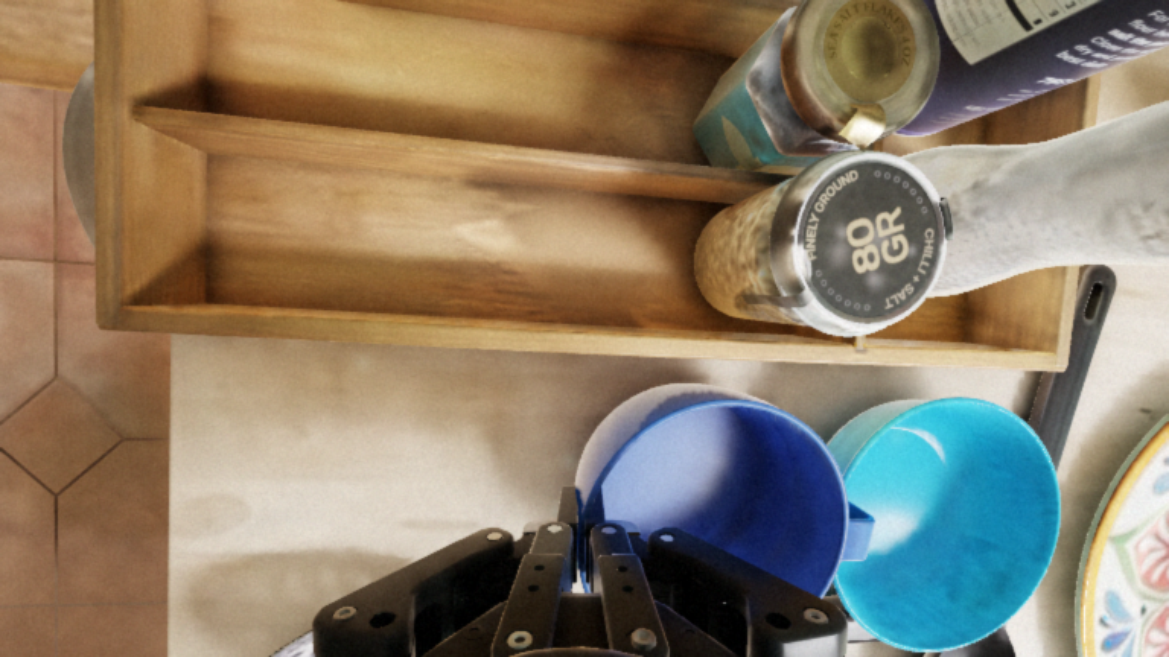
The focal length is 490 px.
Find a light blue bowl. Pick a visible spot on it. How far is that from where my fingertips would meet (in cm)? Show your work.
Where the fingertips would meet: pixel (582, 510), depth ≈ 20.5 cm
Light blue bowl: pixel (955, 551), depth ≈ 25.3 cm
Ahead = object depth - fingertip depth = 25.3 - 20.5 = 4.8 cm
Right of the fingertips ≈ 19.3 cm
Down from the fingertips ≈ 3.9 cm
Straight-line distance = √(ahead² + right² + down²) = √(4.8² + 19.3² + 3.9²) = 20.3 cm
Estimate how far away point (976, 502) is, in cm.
25.3
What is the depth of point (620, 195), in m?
0.215
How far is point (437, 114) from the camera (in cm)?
20.2
